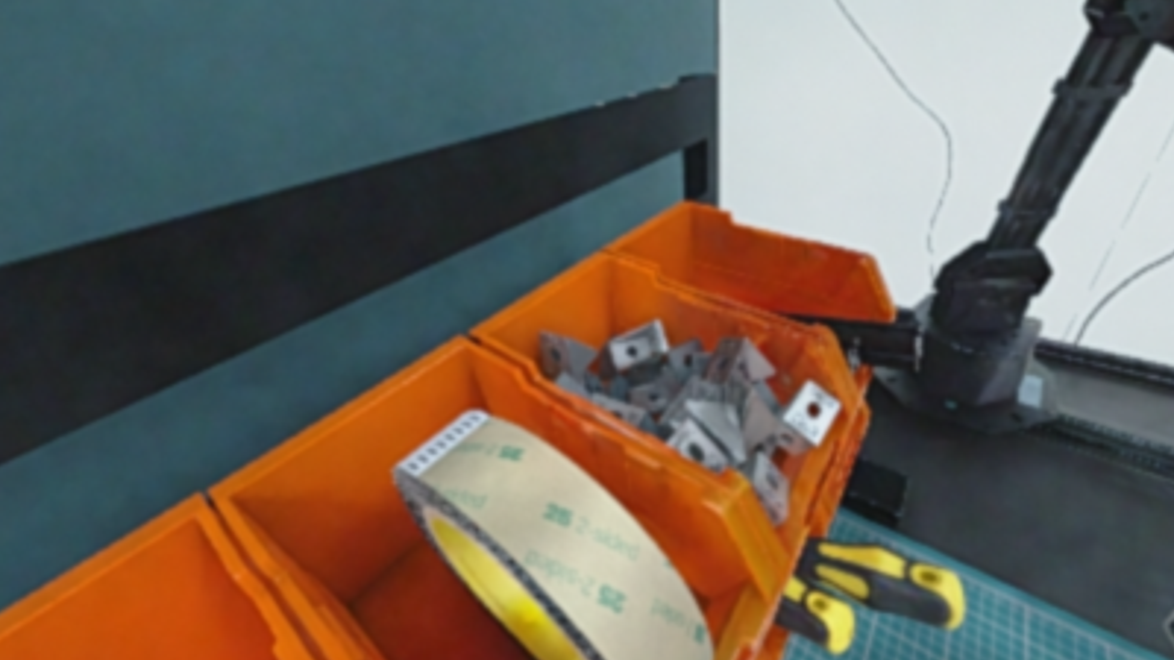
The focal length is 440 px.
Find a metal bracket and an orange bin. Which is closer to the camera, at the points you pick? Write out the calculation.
Metal bracket: at (738, 359), depth: about 21.9 cm
Orange bin: at (606, 309), depth: about 29.9 cm
Compare the depths: 21.9 < 29.9
Closer: metal bracket
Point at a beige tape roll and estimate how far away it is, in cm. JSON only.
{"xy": [597, 599], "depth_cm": 10.1}
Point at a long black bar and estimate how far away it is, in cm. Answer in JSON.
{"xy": [212, 274], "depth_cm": 13.7}
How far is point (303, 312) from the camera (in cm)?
15.9
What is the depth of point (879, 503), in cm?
43.0
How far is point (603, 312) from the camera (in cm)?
29.7
